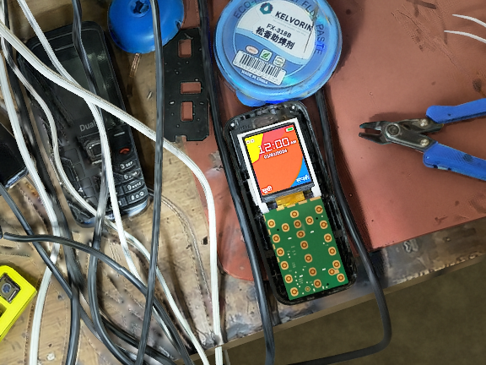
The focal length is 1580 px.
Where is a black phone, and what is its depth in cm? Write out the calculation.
Pixel: (302, 182)
Endpoints: (261, 107), (320, 298)
Size in the image = √((320 − 261)² + (298 − 107)²) = 200 px
Physical size ≈ 11.6 cm
Distance = focal length × physical size / size in the image = 1580 × 11.6 / 200 = 91.6 cm
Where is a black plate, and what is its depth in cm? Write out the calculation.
Pixel: (172, 128)
Endpoints: (184, 29), (186, 141)
Size in the image = √((186 − 184)² + (141 − 29)²) = 112 px
Physical size ≈ 6.9 cm
Distance = focal length × physical size / size in the image = 1580 × 6.9 / 112 = 97.3 cm
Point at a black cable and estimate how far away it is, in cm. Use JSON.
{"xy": [386, 334], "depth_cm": 91.3}
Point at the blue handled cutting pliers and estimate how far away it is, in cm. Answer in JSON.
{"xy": [482, 171], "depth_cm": 89.8}
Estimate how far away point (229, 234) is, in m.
0.894
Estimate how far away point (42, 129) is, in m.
0.899
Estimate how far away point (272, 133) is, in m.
0.896
